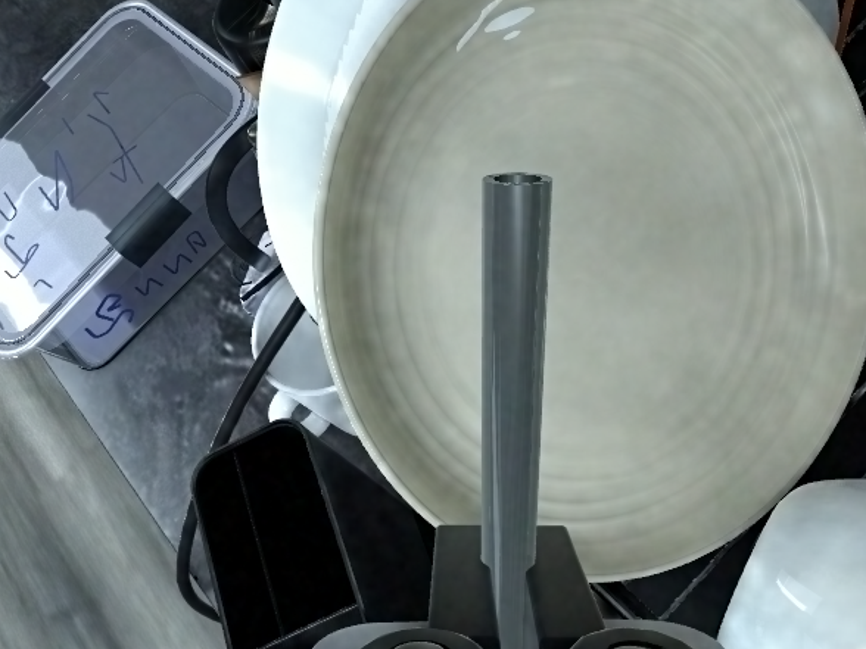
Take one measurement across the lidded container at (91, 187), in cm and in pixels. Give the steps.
Real size ≈ 20.6 cm
Edges: (11, 107), (188, 284)
Size in pixels = √((188 − 11)² + (284 − 107)²) = 250 px
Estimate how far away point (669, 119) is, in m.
0.282
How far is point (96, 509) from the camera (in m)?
1.607
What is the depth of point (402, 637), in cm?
6.4
